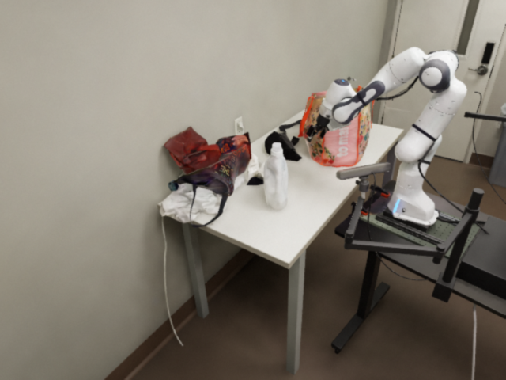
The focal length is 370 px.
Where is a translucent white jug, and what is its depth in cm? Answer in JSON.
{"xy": [273, 169], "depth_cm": 168.3}
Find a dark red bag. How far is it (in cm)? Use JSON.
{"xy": [226, 176], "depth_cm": 170.1}
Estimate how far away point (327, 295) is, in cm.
251.9
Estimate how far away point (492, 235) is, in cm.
155.2
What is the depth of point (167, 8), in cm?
156.2
